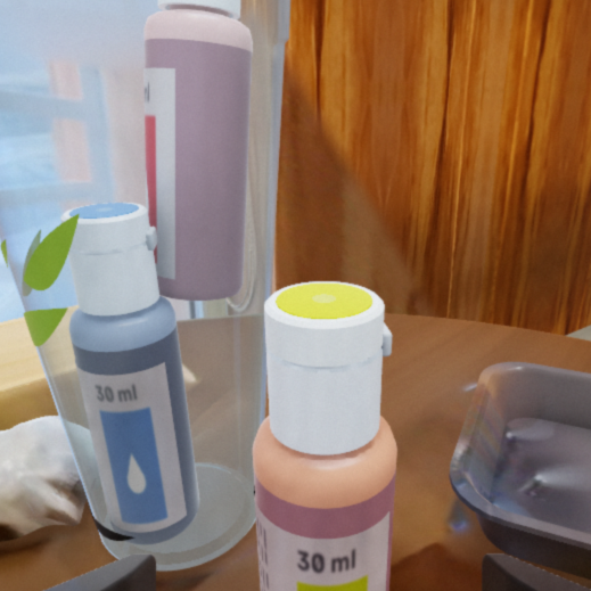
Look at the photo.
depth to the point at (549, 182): 915 mm
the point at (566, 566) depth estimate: 163 mm
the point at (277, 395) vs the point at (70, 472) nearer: The point at (277, 395)
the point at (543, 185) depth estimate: 908 mm
